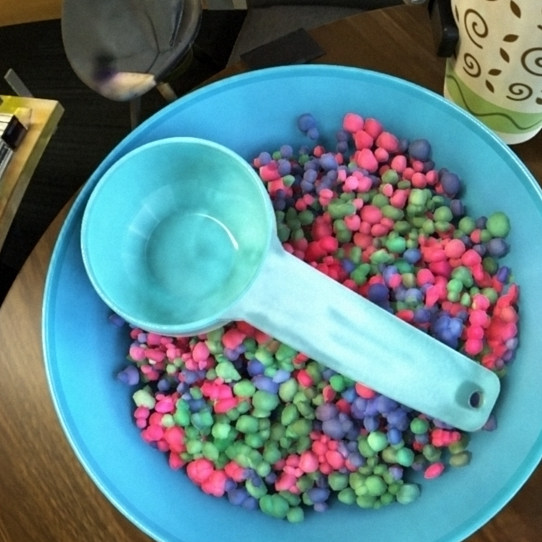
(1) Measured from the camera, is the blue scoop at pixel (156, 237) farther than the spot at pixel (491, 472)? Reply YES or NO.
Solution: YES.
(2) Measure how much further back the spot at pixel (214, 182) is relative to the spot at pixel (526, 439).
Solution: 42 mm.
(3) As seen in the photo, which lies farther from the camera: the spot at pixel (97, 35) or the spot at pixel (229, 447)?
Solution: The spot at pixel (97, 35).
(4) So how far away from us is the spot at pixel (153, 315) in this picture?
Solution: 139 mm.
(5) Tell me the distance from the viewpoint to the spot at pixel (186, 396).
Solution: 146 mm.
